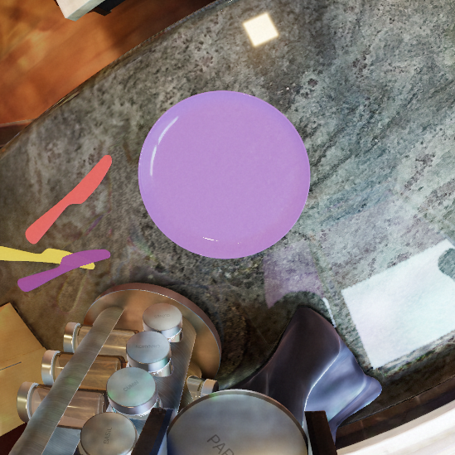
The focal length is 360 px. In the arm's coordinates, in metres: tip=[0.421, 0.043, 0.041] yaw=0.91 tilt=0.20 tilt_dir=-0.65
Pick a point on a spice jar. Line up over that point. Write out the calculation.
Spice jar: pixel (151, 356)
Spot straight below the gripper: (239, 397)
Error right in the picture ~ -0.093 m
Error up in the picture ~ -0.123 m, ignoring height (the point only appears above the landing spot because of the viewpoint)
Picture right, in the arm's axes = (cos(yaw), sin(yaw)) = (cos(0.91), sin(0.91)) = (0.614, 0.790)
Picture up, in the arm's axes = (-sin(yaw), cos(yaw)) = (-0.790, 0.614)
Move = error right * picture right + error up * picture up = -0.093 * (0.614, 0.790) + (-0.123) * (-0.790, 0.614) = (0.040, -0.149) m
New position = tip + move = (0.421, 0.043) + (0.040, -0.149) = (0.461, -0.106) m
Length of the move = sqrt(0.040**2 + (-0.149)**2) = 0.154 m
Lined up before moving (within 0.02 m)? 0.154 >= 0.02, so no
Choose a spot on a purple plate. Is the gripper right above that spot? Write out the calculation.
Purple plate: pixel (199, 166)
Spot straight below the gripper: (239, 397)
Error right in the picture ~ -0.057 m
Error up in the picture ~ 0.029 m
Picture right, in the arm's axes = (cos(yaw), sin(yaw)) = (cos(0.91), sin(0.91)) = (0.614, 0.790)
Picture up, in the arm's axes = (-sin(yaw), cos(yaw)) = (-0.790, 0.614)
Move = error right * picture right + error up * picture up = -0.057 * (0.614, 0.790) + 0.029 * (-0.790, 0.614) = (-0.058, -0.027) m
New position = tip + move = (0.421, 0.043) + (-0.058, -0.027) = (0.363, 0.016) m
Length of the move = sqrt((-0.058)**2 + (-0.027)**2) = 0.064 m
Lined up (within 0.02 m)? 0.064 >= 0.02, so no
